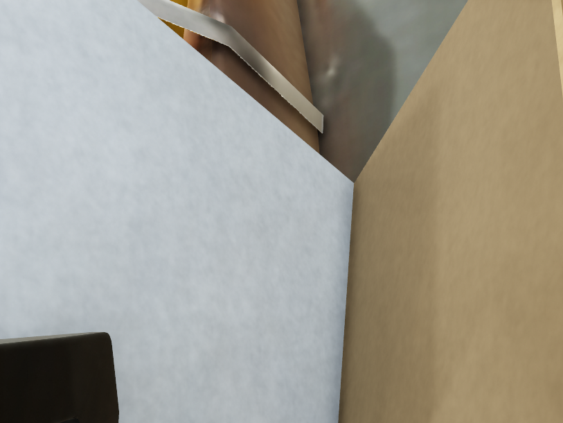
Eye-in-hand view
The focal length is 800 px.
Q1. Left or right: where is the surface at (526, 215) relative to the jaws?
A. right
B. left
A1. A. right

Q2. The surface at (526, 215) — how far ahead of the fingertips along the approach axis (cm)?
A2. 2.8 cm

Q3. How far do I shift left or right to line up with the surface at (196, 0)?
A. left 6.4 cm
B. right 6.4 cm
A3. A. left 6.4 cm

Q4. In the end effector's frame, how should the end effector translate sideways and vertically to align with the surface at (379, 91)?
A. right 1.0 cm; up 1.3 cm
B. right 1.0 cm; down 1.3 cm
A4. A. right 1.0 cm; up 1.3 cm

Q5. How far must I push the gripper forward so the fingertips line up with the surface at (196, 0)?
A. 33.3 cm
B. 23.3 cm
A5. B. 23.3 cm

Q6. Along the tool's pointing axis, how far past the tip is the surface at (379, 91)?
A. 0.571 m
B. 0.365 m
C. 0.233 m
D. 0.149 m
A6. C. 0.233 m

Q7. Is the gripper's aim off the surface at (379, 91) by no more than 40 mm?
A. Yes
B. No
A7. A. Yes

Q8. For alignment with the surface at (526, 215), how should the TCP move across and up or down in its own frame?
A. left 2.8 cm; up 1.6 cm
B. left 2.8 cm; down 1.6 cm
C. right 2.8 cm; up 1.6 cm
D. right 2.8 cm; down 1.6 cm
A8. C. right 2.8 cm; up 1.6 cm

